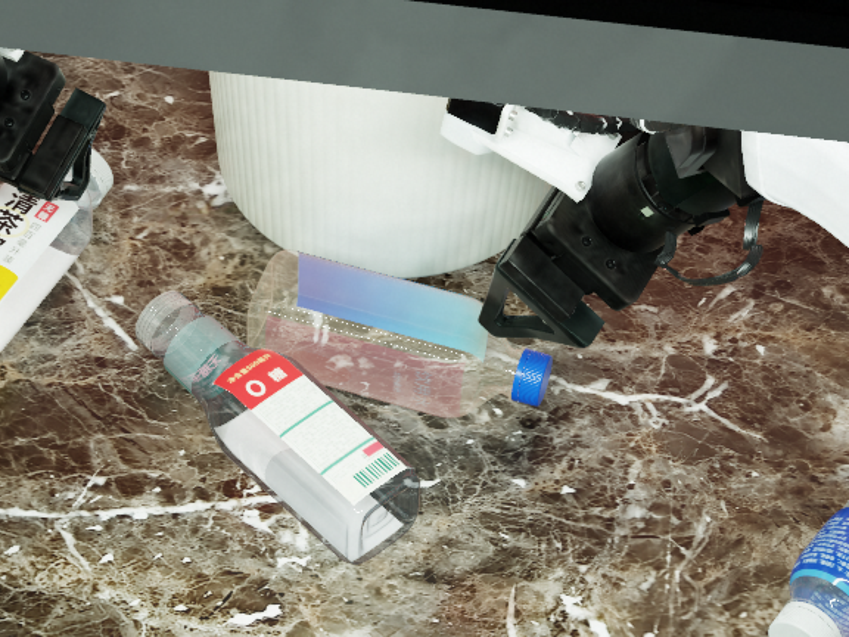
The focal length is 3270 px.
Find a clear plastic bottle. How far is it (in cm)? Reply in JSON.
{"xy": [333, 311], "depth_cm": 191.3}
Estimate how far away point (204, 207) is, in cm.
204.7
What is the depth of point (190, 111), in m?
2.101
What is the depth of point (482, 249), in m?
2.004
